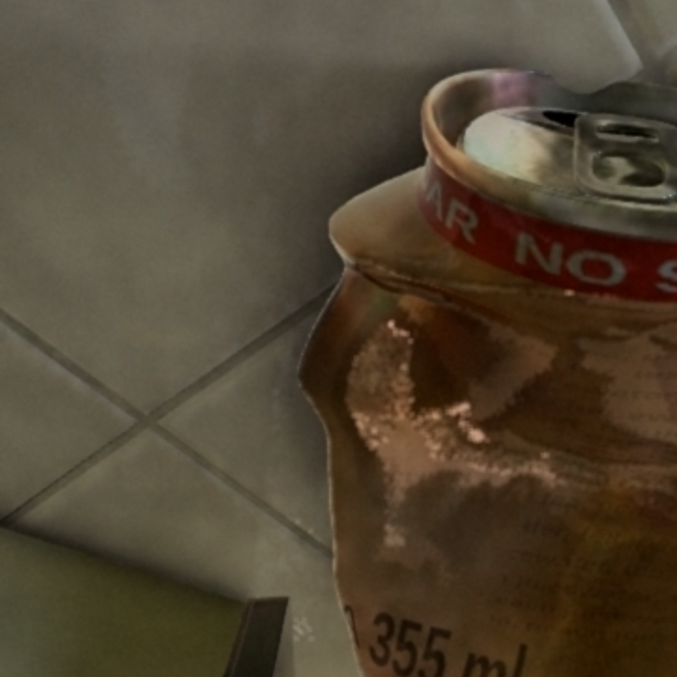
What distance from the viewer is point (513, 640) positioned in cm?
15.6

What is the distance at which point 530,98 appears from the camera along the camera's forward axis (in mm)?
133

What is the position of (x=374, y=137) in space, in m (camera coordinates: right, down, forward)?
(0.006, -0.030, 0.140)

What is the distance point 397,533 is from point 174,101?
80 millimetres

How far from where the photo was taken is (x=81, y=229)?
15.1 cm

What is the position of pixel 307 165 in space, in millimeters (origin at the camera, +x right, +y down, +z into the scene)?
(-4, -26, 143)

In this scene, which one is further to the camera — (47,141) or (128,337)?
(128,337)

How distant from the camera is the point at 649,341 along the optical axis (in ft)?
0.34

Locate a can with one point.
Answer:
[533,302]

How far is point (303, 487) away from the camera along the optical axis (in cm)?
18.6

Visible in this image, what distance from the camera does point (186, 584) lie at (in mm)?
207

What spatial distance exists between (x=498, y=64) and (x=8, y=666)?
143 millimetres

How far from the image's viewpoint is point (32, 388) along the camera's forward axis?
17.1cm

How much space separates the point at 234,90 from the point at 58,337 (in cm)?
5.8

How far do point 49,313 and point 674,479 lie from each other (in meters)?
0.11

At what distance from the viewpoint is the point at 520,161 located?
0.360 ft
